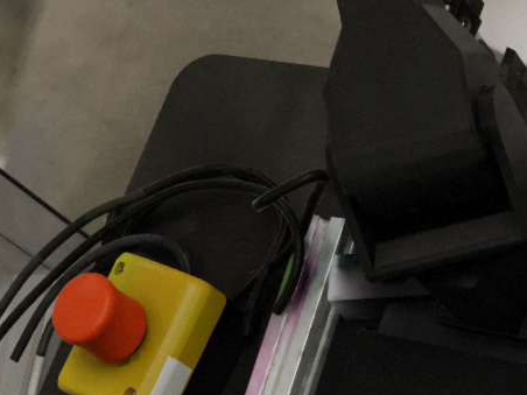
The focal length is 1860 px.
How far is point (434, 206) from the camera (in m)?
0.872
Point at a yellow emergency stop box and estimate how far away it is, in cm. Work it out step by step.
Location: (121, 323)
Opposite edges: (60, 292), (138, 344)
Size in the image = √((138 − 60)² + (344 − 292)²) = 94 px
Physical size ≈ 4.9 cm
Depth = focal length × physical size / size in the image = 1860 × 4.9 / 94 = 97.0 cm
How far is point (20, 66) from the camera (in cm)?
247.5
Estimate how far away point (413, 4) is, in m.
0.821
